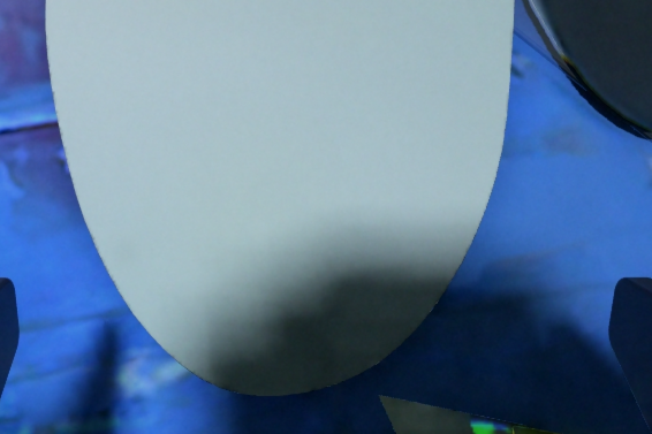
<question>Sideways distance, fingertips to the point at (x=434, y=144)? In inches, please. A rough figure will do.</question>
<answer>Right: 1in</answer>
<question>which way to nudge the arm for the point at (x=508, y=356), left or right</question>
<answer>Right</answer>
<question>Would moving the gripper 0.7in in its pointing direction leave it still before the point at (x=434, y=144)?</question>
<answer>Yes</answer>
